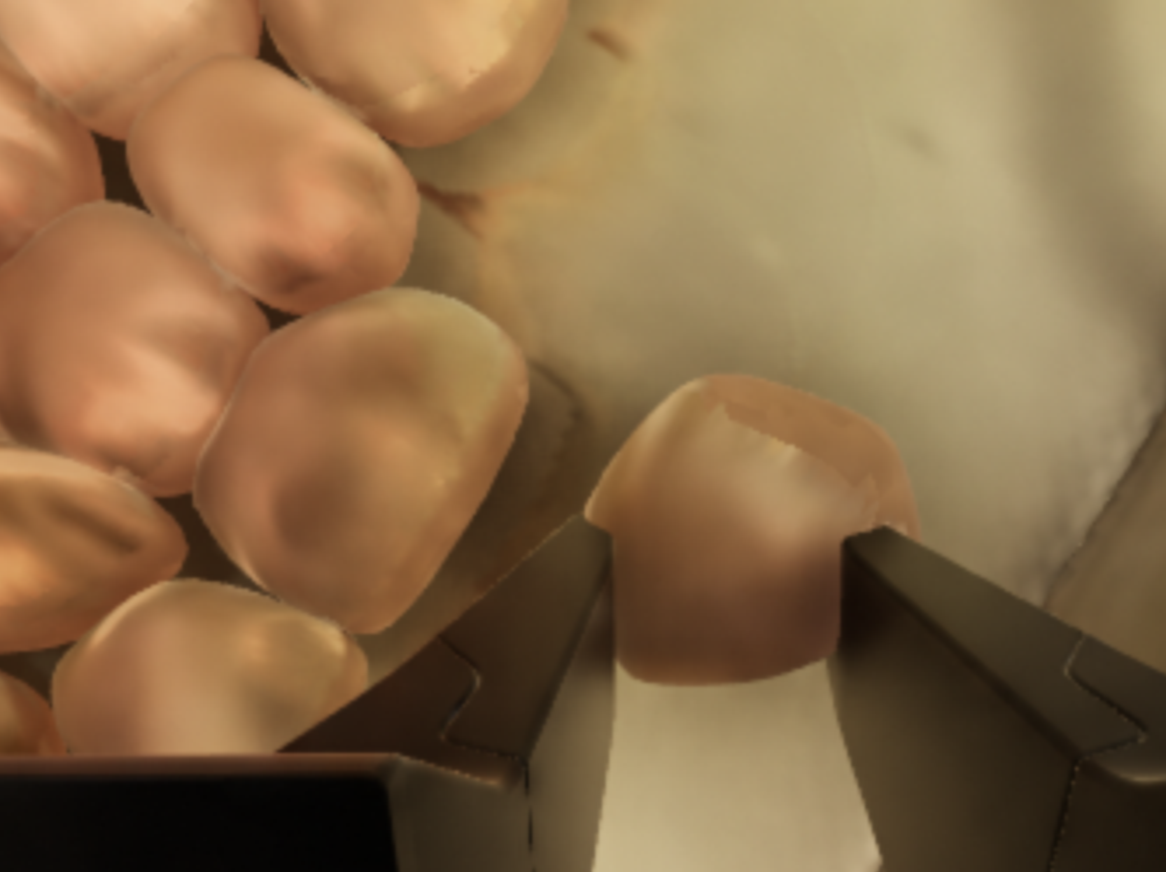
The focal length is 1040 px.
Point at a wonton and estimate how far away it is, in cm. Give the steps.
Pixel: (688, 530)
Edge pixels: (721, 374), (786, 672)
Span in pixels = sqrt((786 - 721)^2 + (672 - 374)^2) = 305 px
True span: about 3.0 cm
Distance = focal length * true span / span in pixels = 1040 * 3.0 / 305 = 10.2 cm
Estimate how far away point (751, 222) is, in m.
0.137
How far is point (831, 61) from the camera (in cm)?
14.0
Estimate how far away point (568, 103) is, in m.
0.135
